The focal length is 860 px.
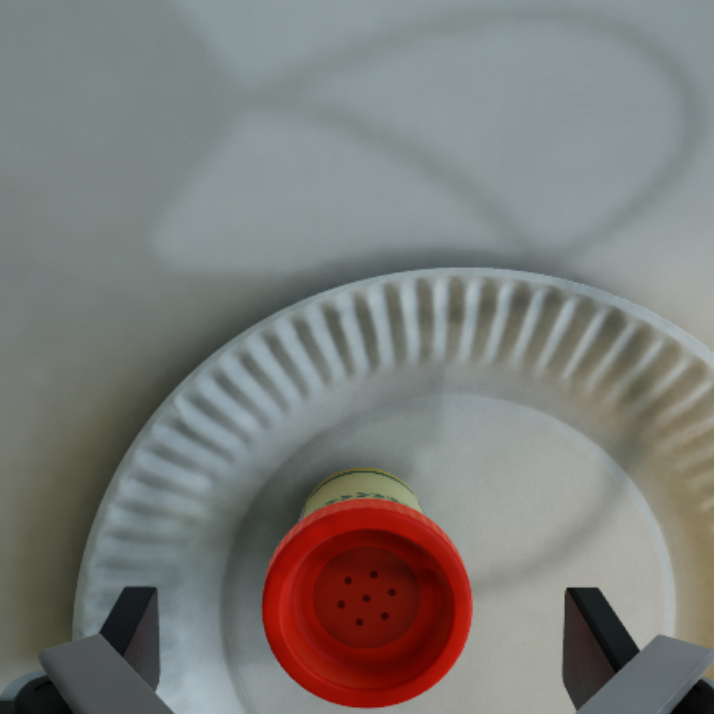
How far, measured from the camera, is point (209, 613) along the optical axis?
267mm

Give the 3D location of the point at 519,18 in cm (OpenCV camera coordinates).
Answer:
(4.6, -9.6, 24.1)

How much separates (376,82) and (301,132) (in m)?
0.026

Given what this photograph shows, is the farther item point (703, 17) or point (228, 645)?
point (228, 645)

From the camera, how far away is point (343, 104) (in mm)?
245

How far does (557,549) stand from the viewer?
10.48 inches

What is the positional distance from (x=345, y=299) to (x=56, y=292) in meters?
0.088

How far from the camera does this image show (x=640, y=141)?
24.8cm

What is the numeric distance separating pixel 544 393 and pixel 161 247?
121 mm

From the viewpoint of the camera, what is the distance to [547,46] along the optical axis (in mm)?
243

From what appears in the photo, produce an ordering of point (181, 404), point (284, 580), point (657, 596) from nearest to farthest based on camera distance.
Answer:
point (284, 580), point (181, 404), point (657, 596)

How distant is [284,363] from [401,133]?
0.244 feet

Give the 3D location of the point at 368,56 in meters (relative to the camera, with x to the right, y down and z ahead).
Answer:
(0.003, -0.086, 0.242)

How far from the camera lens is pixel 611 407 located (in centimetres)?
25.3

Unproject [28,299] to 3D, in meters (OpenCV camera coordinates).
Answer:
(-0.098, -0.017, 0.253)

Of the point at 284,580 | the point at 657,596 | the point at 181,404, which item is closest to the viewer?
the point at 284,580

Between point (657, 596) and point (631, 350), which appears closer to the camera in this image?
point (631, 350)

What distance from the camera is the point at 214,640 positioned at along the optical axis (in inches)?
10.61

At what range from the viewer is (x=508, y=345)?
0.246 metres

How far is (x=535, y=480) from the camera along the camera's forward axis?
262 millimetres

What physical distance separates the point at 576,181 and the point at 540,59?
36mm

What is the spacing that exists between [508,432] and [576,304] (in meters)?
0.046

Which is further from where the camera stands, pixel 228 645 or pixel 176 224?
pixel 228 645
